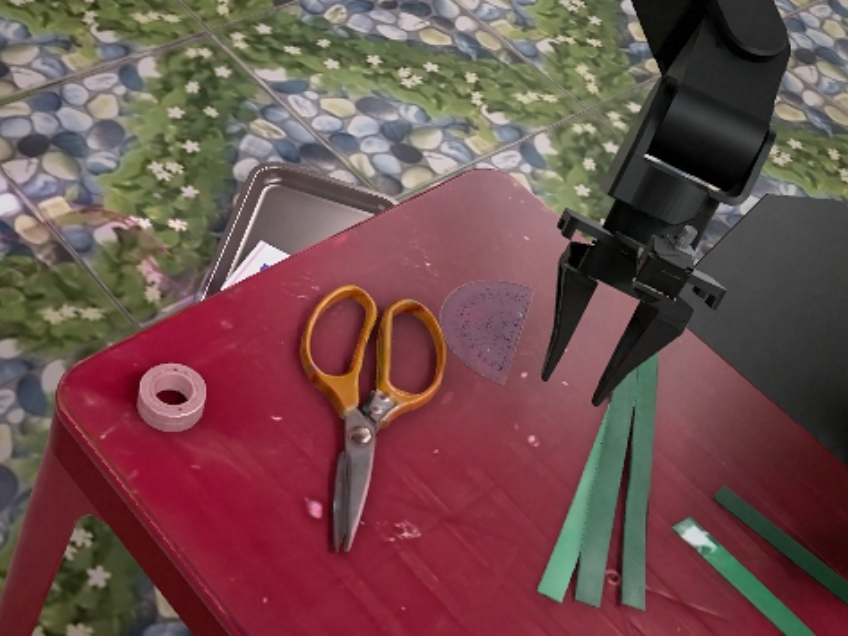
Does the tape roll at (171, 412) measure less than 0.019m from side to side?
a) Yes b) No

b

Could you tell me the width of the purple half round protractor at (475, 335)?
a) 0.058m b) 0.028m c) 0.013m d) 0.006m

a

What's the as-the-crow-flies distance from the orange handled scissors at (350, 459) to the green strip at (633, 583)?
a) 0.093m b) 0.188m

b

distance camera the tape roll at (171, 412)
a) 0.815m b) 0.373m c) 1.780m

a

